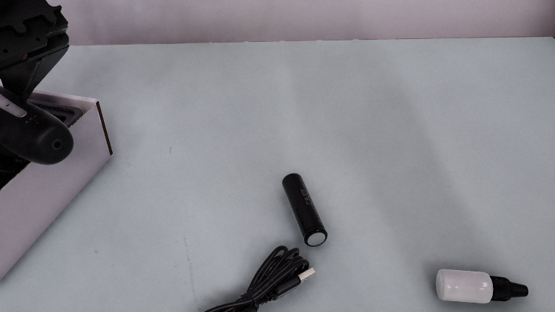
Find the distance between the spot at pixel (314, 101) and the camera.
504 mm from the camera.
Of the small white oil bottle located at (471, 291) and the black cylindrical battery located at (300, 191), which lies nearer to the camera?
Looks like the small white oil bottle.
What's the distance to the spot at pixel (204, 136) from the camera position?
Close to 454 mm.
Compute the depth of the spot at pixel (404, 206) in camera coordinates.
That's 376 mm.
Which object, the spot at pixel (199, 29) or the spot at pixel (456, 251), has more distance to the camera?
Looks like the spot at pixel (199, 29).
